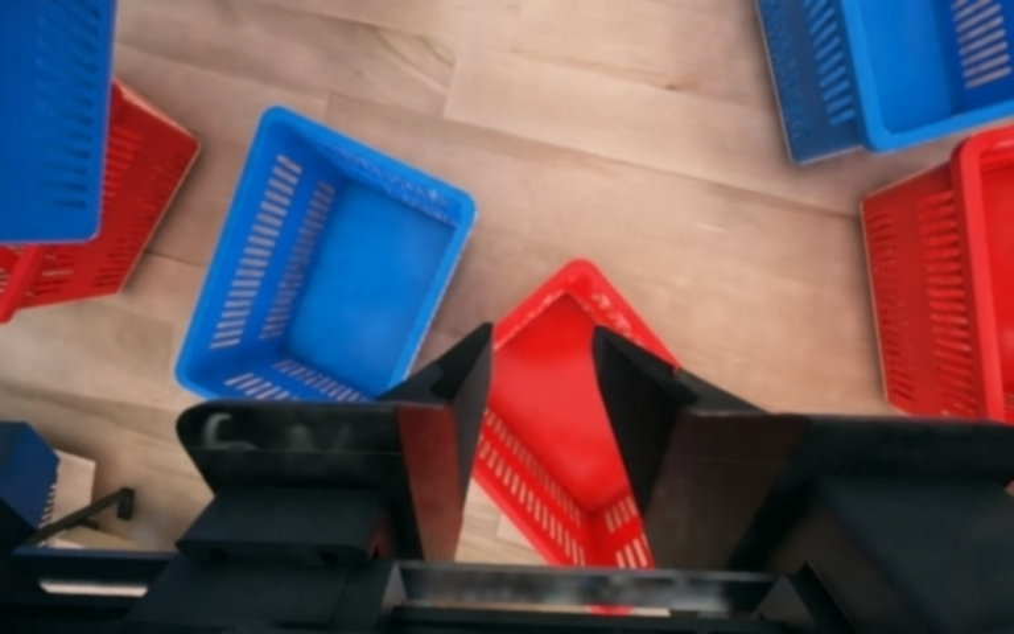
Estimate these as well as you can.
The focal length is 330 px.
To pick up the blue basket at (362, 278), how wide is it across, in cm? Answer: 11.7 cm wide.
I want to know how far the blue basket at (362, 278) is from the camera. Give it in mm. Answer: That's 223 mm.
